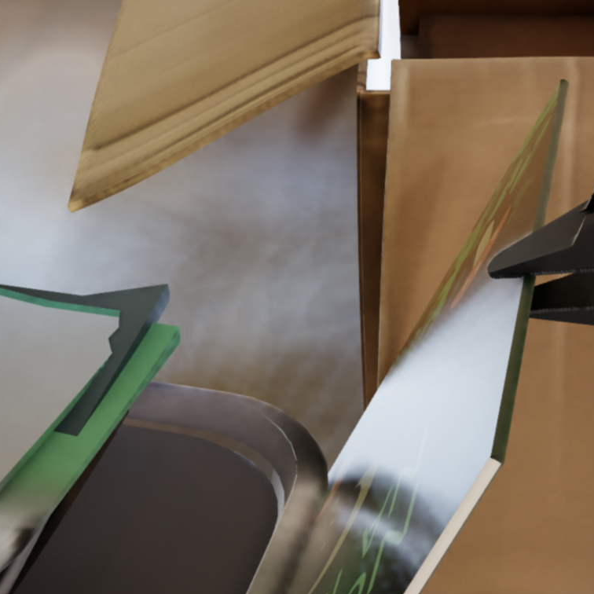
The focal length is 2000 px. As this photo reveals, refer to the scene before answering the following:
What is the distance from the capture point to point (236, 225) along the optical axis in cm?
101.9

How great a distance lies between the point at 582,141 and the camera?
2.340 feet

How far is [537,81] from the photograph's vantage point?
28.52 inches

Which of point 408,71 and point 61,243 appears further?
point 61,243

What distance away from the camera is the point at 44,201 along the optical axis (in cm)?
104.4

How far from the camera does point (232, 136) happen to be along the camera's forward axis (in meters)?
1.09

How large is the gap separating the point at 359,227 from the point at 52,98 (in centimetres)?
40.2

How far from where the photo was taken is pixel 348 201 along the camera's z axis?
1.03 m

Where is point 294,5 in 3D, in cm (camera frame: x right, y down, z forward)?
(-0.1, -11.9, 81.2)

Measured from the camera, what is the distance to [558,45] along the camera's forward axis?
1.14 m

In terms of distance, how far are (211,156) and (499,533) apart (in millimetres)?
451

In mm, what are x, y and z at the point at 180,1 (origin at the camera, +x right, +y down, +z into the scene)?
(-52, -131, 884)

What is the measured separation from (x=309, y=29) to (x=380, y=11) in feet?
0.11

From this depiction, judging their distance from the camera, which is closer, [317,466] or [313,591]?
[313,591]

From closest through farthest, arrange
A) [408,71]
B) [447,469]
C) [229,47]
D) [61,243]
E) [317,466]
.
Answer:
1. [447,469]
2. [317,466]
3. [408,71]
4. [229,47]
5. [61,243]

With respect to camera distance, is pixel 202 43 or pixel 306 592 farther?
pixel 202 43

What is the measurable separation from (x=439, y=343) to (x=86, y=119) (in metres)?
0.57

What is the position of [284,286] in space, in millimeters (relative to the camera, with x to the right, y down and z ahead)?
(-6, -5, 973)

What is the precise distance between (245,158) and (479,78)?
35.8cm

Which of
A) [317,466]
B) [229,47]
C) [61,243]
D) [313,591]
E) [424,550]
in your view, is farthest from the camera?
[61,243]

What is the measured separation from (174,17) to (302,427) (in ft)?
0.81

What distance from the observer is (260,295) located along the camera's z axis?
96.7 centimetres

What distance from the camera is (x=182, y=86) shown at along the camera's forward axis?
814mm
